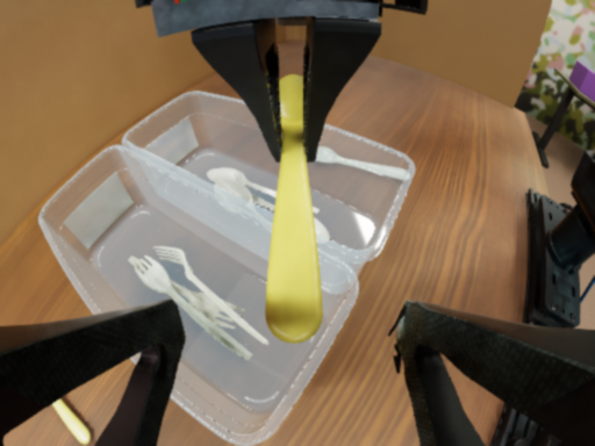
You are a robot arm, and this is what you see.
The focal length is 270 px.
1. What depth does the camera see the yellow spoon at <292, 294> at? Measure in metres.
0.099 m
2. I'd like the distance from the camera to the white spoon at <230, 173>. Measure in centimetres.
34.3 cm
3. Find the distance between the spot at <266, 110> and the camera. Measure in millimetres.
103 mm
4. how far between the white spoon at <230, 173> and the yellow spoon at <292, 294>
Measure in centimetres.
27.3 cm
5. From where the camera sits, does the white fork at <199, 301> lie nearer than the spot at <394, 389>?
No
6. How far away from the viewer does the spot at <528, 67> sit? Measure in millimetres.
451 mm
